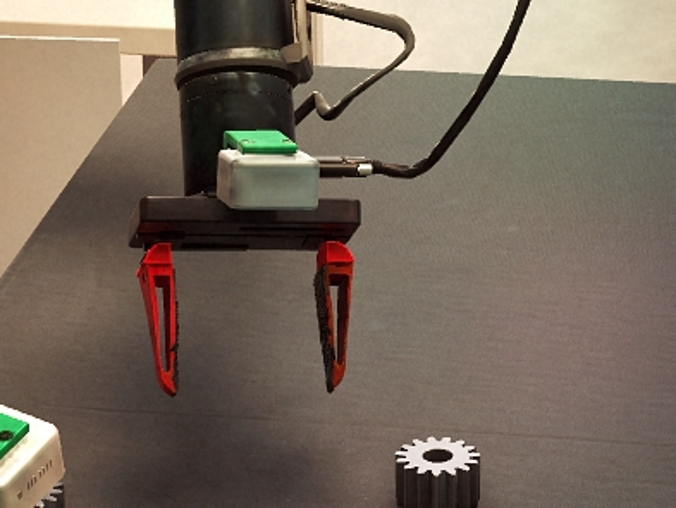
I want to know how far point (172, 369) is from the camera. I need it in centimetres.
Answer: 140 centimetres.
Give me the range from the camera to point (117, 66). I need it in centimetres.
Answer: 235 centimetres.
Looking at this photo, what's the depth of the gear at (432, 469)? I need it in centimetres.
Answer: 143 centimetres.
Could you tell me how far apart point (284, 241) and point (635, 284) really are? I need it in centimetres.
Answer: 33 centimetres.
ok so point (42, 284) and point (284, 241), which one is further away from the camera in this shot
Answer: Point (42, 284).
